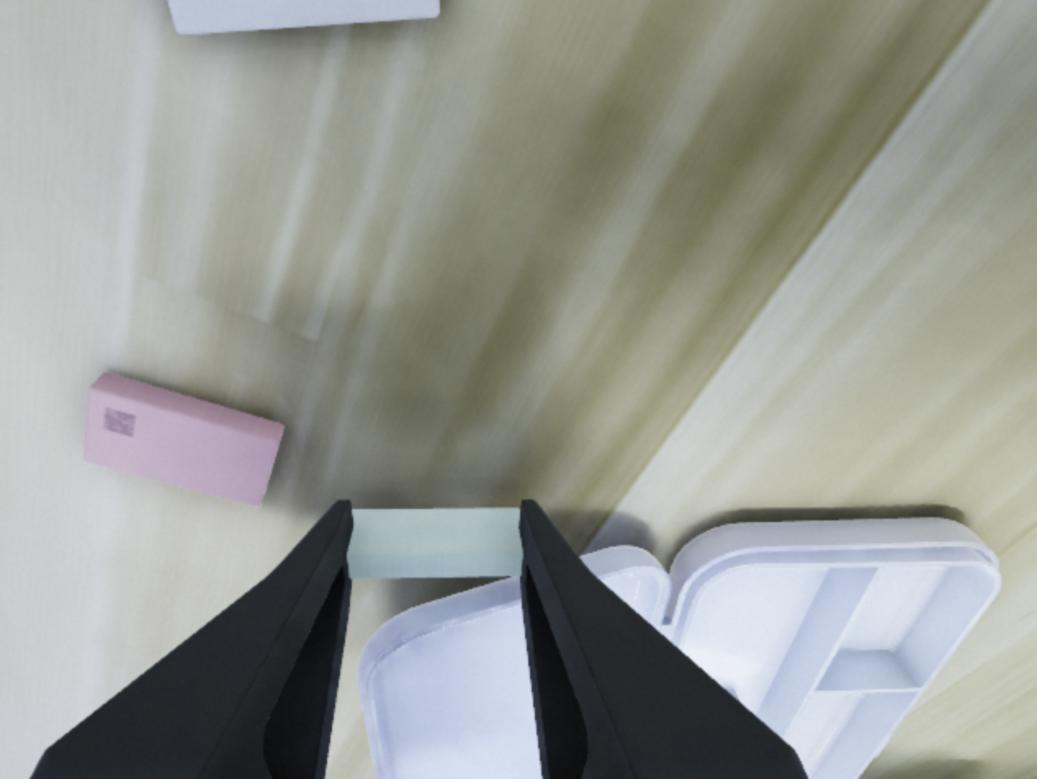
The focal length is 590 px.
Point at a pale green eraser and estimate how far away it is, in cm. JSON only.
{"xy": [496, 549], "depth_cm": 13.2}
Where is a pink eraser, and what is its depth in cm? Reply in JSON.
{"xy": [166, 432], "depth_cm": 14.2}
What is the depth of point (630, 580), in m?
0.176
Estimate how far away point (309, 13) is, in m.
0.095
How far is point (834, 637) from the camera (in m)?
0.179
